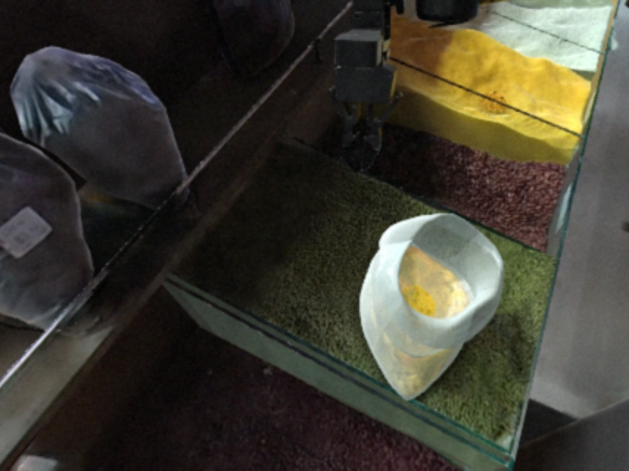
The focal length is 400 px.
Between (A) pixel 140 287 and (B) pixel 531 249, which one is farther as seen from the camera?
(B) pixel 531 249

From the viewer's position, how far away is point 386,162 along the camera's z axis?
885 mm

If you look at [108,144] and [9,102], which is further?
[9,102]

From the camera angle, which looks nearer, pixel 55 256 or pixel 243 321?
pixel 55 256

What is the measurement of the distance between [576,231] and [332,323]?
137.4cm

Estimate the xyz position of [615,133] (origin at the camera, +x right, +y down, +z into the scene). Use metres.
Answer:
(1.386, -0.472, 1.753)

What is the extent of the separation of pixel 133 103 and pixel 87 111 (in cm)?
4.6

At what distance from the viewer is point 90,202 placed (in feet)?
1.753

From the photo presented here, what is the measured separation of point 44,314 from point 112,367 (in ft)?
0.602

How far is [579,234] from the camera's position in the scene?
1475mm

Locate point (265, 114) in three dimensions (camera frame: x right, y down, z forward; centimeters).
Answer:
(-7.2, -18.3, 60.4)

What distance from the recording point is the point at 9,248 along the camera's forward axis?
14.38 inches

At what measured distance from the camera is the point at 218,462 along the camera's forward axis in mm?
609

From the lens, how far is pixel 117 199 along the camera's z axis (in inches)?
20.95

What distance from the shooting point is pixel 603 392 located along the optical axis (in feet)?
3.800

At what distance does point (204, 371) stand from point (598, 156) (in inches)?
72.89

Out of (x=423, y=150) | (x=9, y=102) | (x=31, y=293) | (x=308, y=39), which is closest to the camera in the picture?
(x=31, y=293)

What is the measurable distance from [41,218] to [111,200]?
0.493ft

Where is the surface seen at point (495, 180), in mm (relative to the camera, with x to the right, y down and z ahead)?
(392, -119, 836)

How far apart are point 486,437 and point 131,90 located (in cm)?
57.7

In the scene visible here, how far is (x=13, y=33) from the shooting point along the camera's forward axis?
430 mm

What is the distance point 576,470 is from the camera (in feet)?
1.665

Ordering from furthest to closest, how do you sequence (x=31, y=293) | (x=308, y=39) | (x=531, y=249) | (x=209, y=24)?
(x=308, y=39) > (x=209, y=24) > (x=531, y=249) > (x=31, y=293)
